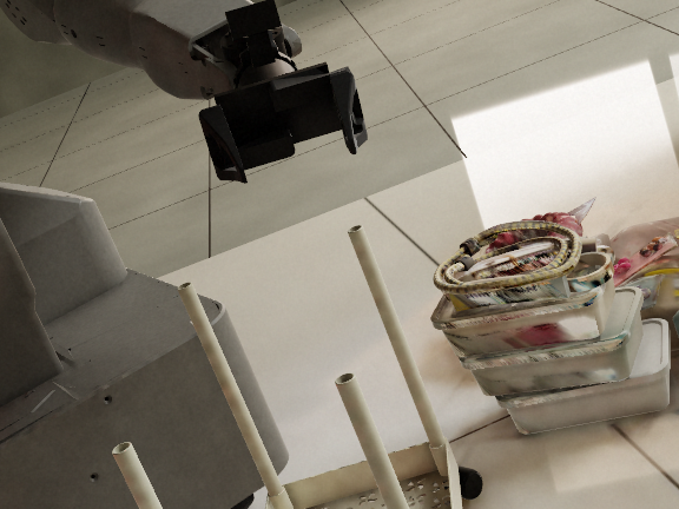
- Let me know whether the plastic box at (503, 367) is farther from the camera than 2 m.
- no
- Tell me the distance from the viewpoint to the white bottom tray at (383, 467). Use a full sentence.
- The image puts the white bottom tray at (383, 467) at a depth of 0.88 m.
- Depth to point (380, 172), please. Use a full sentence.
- The camera is separated from point (380, 172) by 2.36 m.
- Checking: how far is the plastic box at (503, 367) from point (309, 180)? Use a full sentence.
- The actual distance between the plastic box at (503, 367) and point (309, 180) is close to 1.25 m.
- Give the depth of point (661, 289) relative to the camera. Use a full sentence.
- The depth at point (661, 289) is 1.36 m.
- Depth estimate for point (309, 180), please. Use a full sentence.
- By my estimate, point (309, 180) is 2.48 m from the camera.
